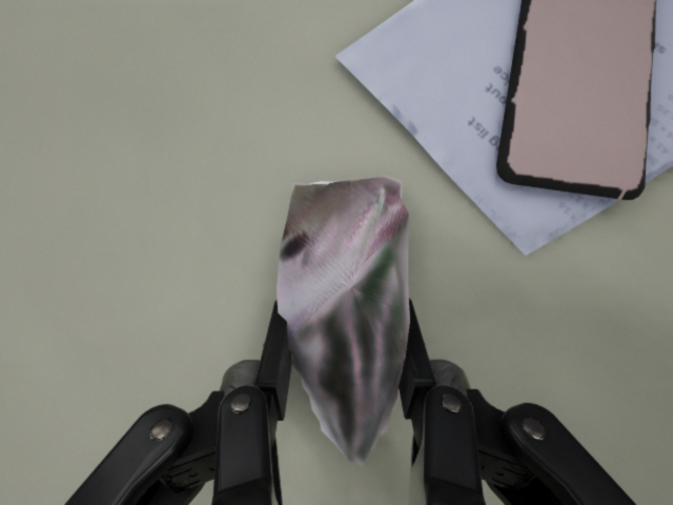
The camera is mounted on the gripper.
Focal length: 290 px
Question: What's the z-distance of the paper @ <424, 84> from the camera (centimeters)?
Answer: 16.5 cm.

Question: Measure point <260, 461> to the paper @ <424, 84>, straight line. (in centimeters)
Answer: 18.6 cm.

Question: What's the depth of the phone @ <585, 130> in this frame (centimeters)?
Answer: 15.5 cm.

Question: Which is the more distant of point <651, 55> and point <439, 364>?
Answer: Point <651, 55>.

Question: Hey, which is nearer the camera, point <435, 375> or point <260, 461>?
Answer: Point <260, 461>.

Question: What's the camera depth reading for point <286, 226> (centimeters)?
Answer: 11.2 cm.

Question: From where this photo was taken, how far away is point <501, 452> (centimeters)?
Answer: 7.1 cm.

